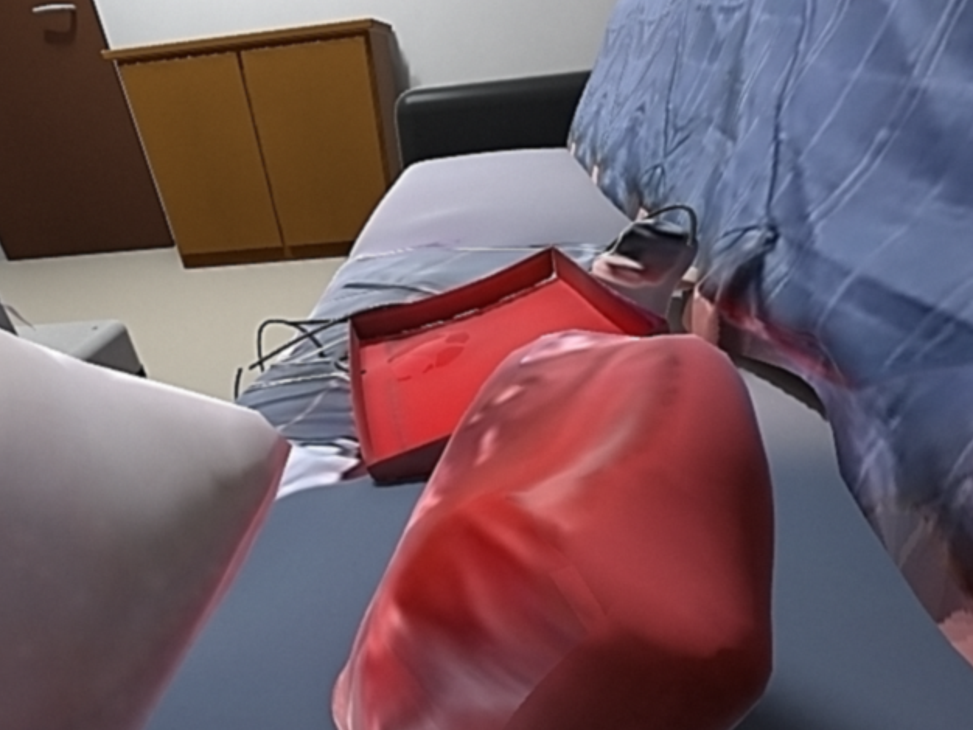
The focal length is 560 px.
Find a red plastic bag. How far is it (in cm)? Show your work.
Pixel: (502, 674)
Opposite edges: (408, 523), (759, 699)
Apparent size = sqrt((759 - 408)^2 + (699 - 523)^2) = 393 px
Real size: about 9.6 cm
Depth = focal length * real size / apparent size = 560 * 9.6 / 393 = 13.7 cm
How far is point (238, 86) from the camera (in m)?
2.05
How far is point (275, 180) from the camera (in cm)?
220.7
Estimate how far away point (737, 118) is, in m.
0.68
